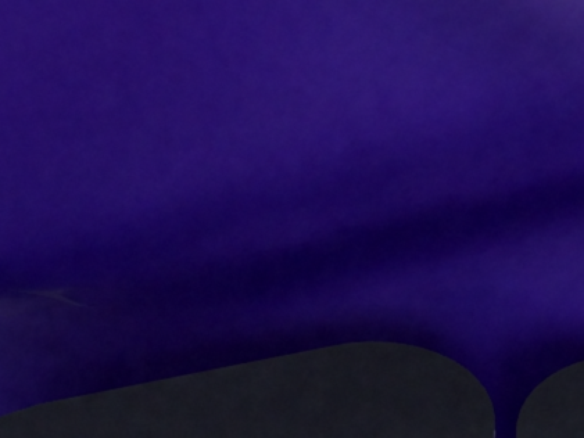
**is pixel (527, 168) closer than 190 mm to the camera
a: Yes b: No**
a: Yes

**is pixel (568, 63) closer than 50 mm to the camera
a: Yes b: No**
b: No

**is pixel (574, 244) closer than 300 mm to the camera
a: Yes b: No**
a: Yes

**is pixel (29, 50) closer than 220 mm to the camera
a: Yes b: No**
a: Yes

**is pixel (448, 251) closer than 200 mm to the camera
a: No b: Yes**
b: Yes

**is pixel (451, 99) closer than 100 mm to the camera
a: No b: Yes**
a: No

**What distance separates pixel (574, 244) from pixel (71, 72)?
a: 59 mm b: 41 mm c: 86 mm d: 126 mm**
a: 59 mm

